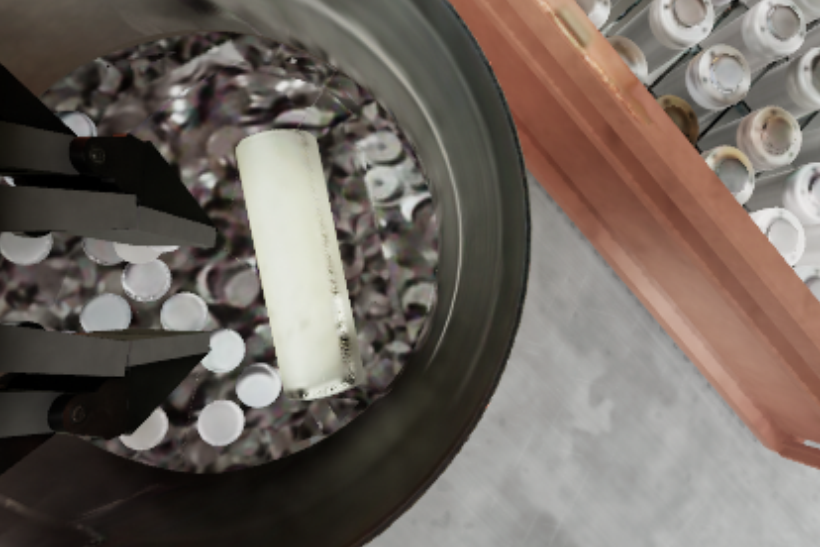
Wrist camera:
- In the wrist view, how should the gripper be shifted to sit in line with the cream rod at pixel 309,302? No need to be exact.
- Right: 0.03 m; down: 0.00 m
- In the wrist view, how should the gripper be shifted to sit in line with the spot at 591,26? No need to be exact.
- Right: 0.15 m; up: 0.12 m
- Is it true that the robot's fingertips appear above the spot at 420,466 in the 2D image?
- Yes
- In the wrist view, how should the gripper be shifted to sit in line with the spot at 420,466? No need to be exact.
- Right: 0.08 m; down: 0.05 m
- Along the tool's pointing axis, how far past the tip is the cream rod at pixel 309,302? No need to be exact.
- Roughly 0.05 m
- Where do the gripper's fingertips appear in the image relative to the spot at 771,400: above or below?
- Above
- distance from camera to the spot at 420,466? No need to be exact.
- Roughly 0.15 m
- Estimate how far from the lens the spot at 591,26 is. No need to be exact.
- Roughly 0.23 m
